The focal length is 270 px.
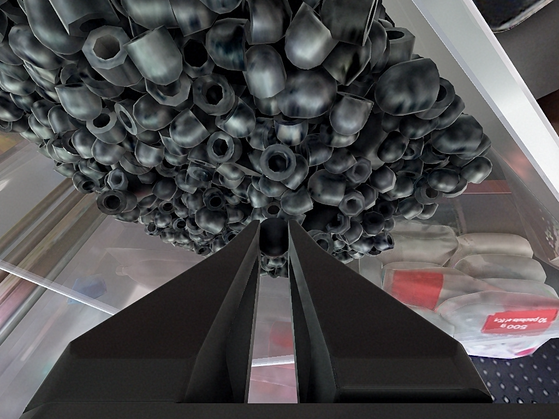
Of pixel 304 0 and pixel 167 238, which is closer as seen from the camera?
pixel 304 0

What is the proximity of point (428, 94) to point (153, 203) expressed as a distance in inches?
6.41

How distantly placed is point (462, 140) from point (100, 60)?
143 mm

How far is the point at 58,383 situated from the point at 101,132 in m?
0.110

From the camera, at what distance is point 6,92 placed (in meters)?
0.149

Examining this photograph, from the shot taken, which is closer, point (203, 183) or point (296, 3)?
point (296, 3)

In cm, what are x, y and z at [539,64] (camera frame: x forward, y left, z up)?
(17.0, -16.3, 9.1)

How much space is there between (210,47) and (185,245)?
0.639 feet

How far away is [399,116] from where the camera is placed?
118 millimetres

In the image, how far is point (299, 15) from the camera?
2.75 inches

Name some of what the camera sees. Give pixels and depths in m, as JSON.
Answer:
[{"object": "black bead", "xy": [270, 242], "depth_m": 0.102}]

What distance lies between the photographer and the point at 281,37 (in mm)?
78

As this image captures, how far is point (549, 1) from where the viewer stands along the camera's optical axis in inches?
5.49

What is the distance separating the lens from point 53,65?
10.0 centimetres

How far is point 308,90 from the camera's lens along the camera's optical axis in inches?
3.40

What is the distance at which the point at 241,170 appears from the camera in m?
0.132

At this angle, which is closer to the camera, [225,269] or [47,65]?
[225,269]

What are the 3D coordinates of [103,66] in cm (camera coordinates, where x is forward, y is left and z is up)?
(7.3, 4.7, 3.8)
